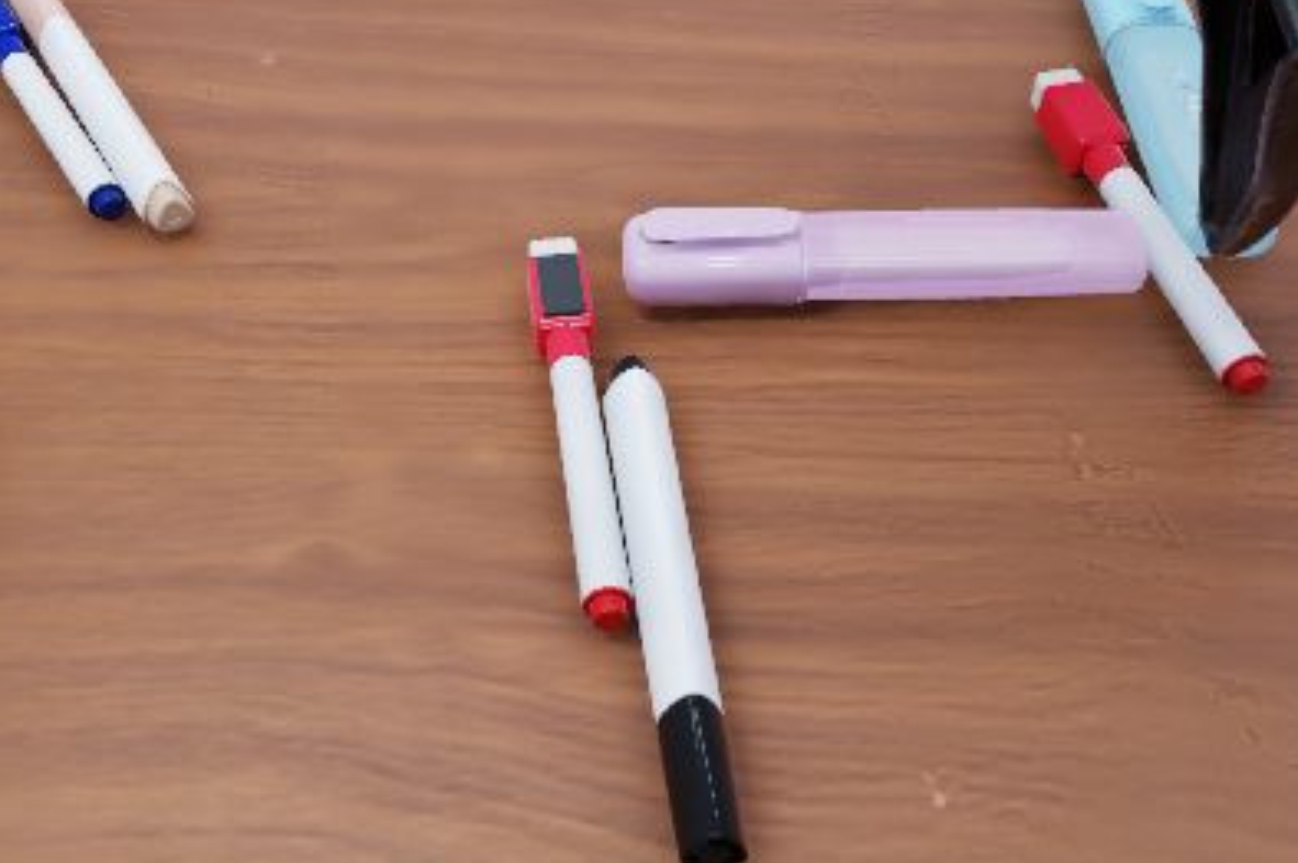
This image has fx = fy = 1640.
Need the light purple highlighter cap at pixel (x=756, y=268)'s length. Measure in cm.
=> 4.0 centimeters.
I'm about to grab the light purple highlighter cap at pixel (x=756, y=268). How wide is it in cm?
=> 2.1 centimeters.
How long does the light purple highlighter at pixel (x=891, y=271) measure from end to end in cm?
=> 7.9 centimeters.
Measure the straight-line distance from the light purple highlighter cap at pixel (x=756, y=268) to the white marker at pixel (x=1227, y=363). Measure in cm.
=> 10.4 centimeters.
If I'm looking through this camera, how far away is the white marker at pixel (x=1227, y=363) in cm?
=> 35.8 centimeters.
